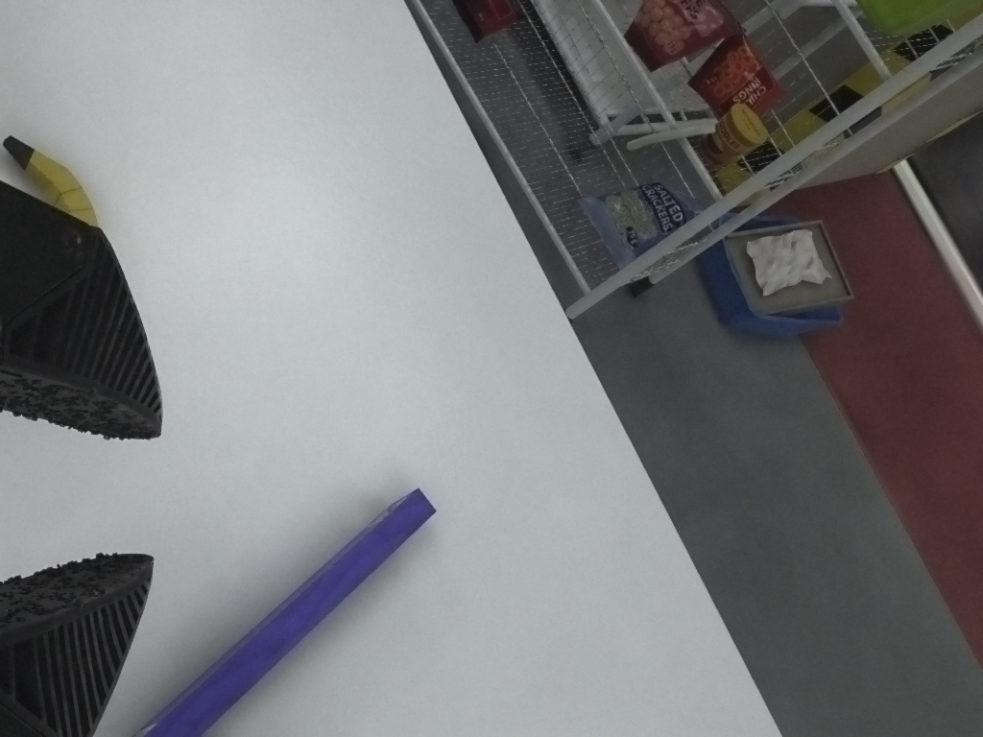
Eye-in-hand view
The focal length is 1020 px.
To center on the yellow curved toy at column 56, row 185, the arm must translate left.
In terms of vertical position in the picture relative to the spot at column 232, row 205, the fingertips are further down.
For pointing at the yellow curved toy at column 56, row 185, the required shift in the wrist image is up.
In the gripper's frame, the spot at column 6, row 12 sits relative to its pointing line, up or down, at 16 cm up.
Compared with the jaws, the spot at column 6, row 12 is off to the left.
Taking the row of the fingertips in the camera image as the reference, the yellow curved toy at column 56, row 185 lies above it.
